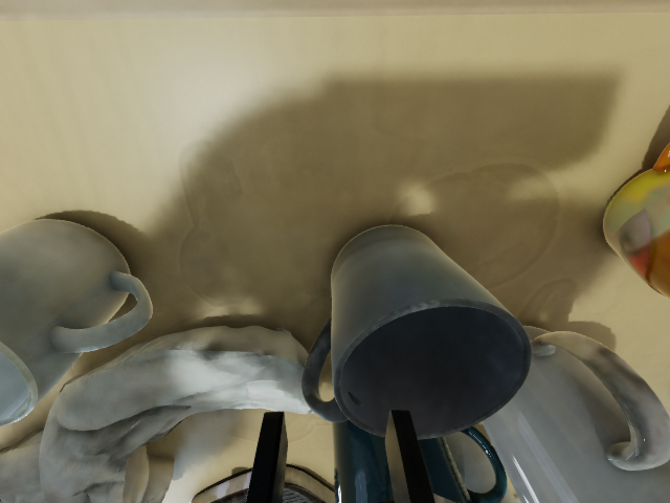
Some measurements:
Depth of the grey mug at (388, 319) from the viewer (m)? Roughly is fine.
I'd estimate 0.11 m.
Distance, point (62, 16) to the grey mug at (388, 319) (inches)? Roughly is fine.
The distance is about 8 in.
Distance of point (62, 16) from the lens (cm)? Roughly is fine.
Depth: 12 cm.
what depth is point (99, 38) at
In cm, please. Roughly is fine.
Depth: 13 cm.
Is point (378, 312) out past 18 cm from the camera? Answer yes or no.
No
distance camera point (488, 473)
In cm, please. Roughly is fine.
Around 26 cm.
